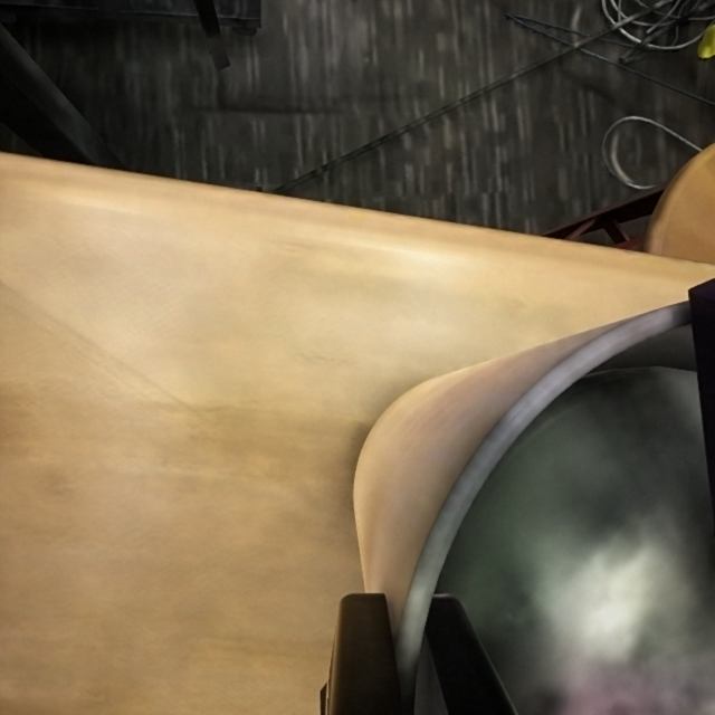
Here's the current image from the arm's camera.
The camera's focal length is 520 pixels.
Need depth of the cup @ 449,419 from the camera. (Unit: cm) Relative to the camera, the cup @ 449,419 sits at a depth of 8.4 cm.
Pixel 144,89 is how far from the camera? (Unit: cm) Pixel 144,89 lies at roughly 115.7 cm from the camera.
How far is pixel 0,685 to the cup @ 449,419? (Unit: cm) The actual distance between pixel 0,685 and the cup @ 449,419 is close to 18.6 cm.
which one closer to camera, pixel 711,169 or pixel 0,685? Comparing pixel 711,169 and pixel 0,685, the smaller distance from the camera belongs to pixel 0,685.
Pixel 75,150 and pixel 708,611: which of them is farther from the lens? Between pixel 75,150 and pixel 708,611, the one lying at greater depth is pixel 75,150.
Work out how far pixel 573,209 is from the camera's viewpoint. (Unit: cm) The image puts pixel 573,209 at a depth of 124.3 cm.
